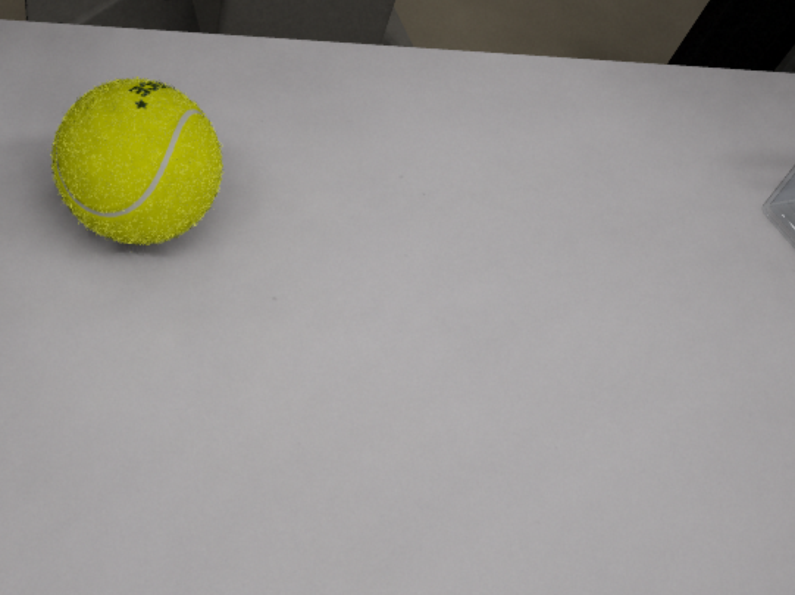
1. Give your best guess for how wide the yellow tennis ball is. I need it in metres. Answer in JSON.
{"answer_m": 0.065}
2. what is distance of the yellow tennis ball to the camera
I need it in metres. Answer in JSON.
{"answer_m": 0.296}
